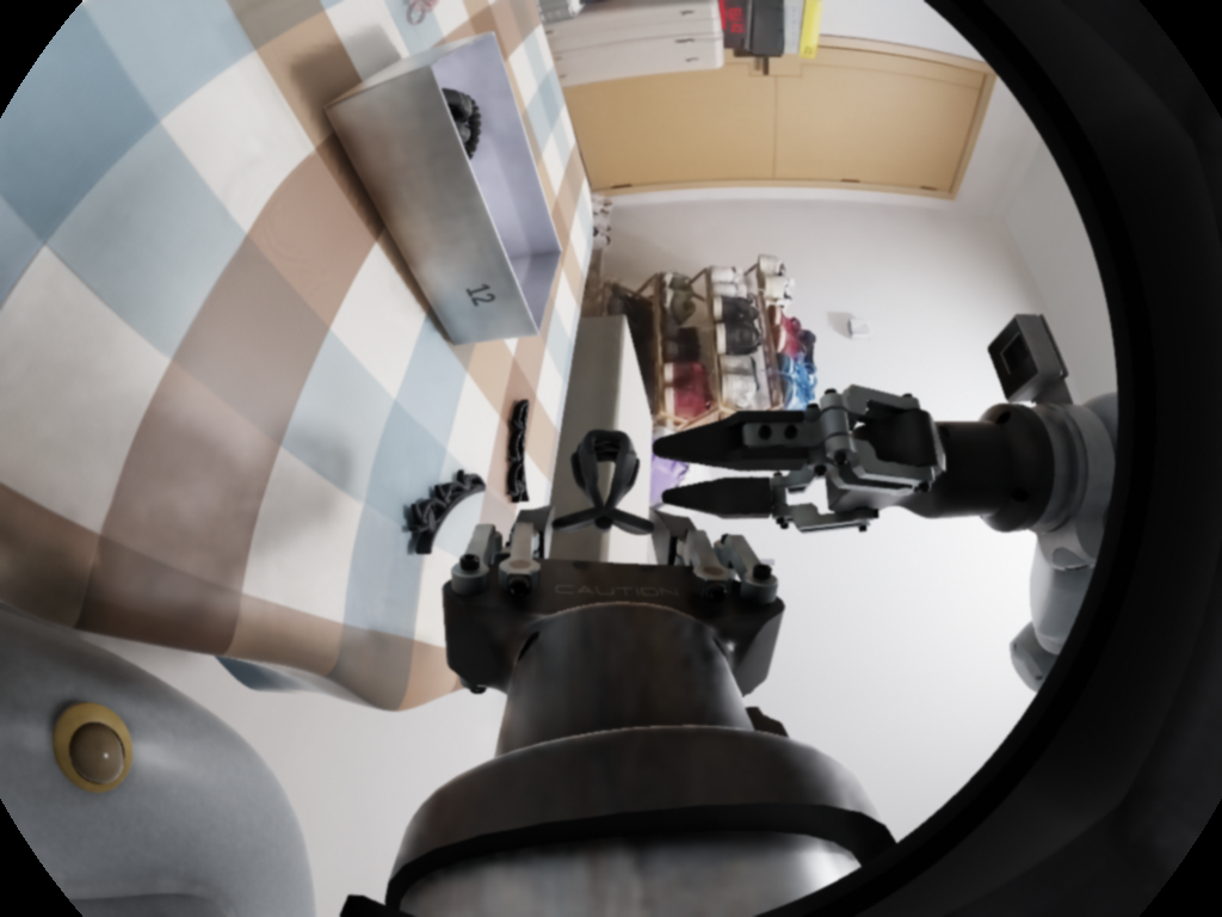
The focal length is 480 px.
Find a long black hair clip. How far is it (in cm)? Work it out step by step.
Position in the image: (520, 412)
Endpoints: (518, 402), (518, 502)
Size in the image = 502 - 402 = 100 px
Actual size: about 8.9 cm
Depth = focal length * actual size / size in the image = 480 * 8.9 / 100 = 42.7 cm
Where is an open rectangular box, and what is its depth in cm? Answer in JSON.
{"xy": [489, 258], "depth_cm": 25.3}
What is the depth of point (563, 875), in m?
0.030
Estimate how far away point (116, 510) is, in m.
0.094
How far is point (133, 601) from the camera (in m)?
0.094
